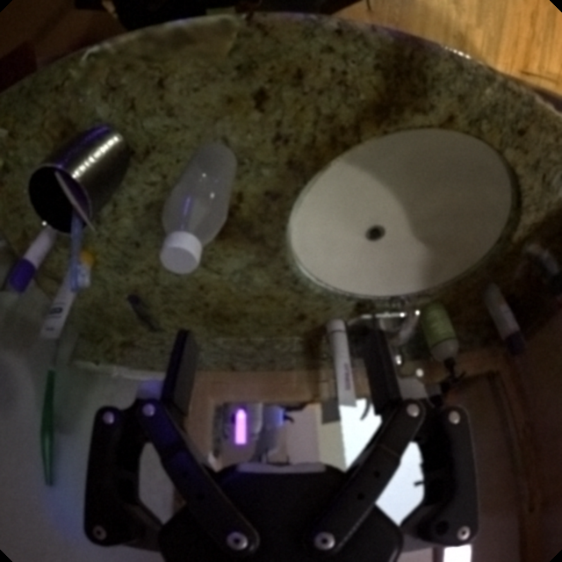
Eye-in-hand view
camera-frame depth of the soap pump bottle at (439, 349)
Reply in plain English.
Approximately 44.3 centimeters.
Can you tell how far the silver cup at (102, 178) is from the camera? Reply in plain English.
19.0 centimeters from the camera.
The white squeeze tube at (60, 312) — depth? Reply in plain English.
28.4 centimeters.
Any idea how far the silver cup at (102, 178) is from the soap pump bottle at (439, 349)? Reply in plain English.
~57.4 centimeters
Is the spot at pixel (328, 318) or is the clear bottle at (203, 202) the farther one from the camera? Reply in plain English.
The spot at pixel (328, 318).
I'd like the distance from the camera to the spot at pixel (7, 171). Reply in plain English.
I'd say 22.2 centimeters.
